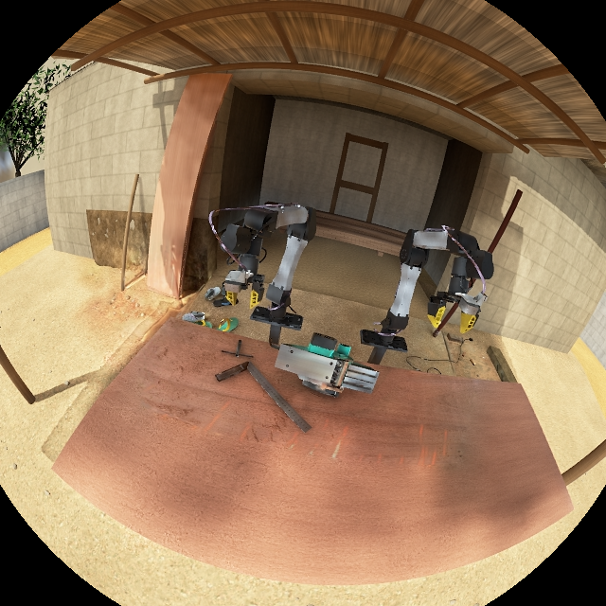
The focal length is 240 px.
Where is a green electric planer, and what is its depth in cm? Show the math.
Location: (314, 361)
Edges: (280, 344), (374, 386)
Size in pixels = sqrt((374 - 280)^2 + (386 - 344)^2) = 103 px
Real size ≈ 30.7 cm
Depth = focal length * real size / size in pixels = 240 * 30.7 / 103 = 71.5 cm
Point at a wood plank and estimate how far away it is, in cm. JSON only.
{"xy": [201, 89], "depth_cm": 127.4}
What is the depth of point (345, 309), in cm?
213.5
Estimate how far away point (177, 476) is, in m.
0.396
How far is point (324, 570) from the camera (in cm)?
27.1
